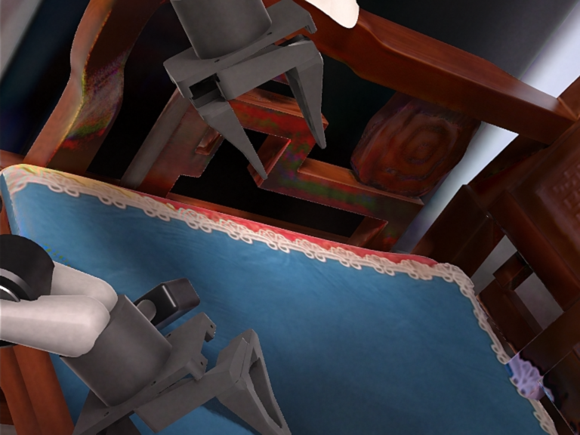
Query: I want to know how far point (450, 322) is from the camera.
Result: 138 cm
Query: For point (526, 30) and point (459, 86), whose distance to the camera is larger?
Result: point (526, 30)
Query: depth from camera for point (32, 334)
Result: 77 cm
